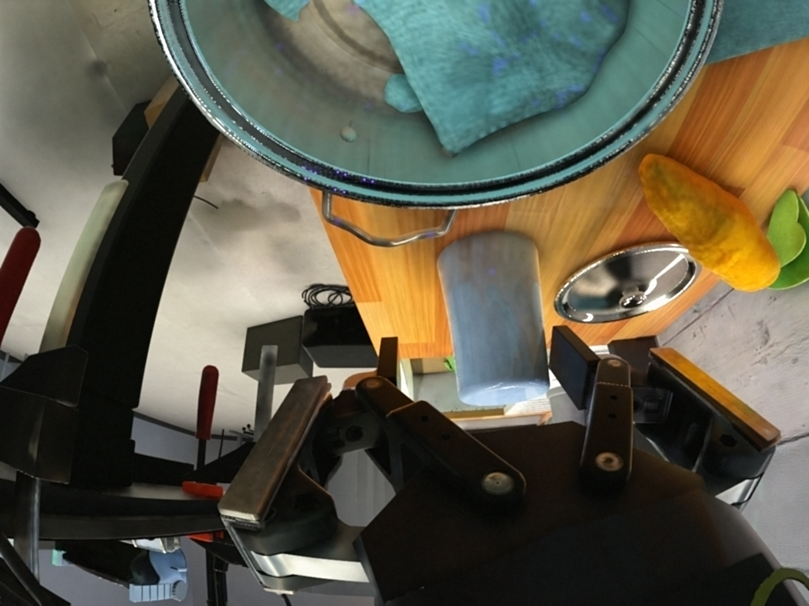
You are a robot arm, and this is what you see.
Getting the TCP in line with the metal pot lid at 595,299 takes 3.4 in to the right and 0.2 in up.
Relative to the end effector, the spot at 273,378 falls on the left.
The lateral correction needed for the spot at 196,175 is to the left.
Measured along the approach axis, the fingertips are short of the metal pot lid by 1.9 in.
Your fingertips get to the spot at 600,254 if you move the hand 2.7 in to the right, 1.5 in up and 0.7 in forward.
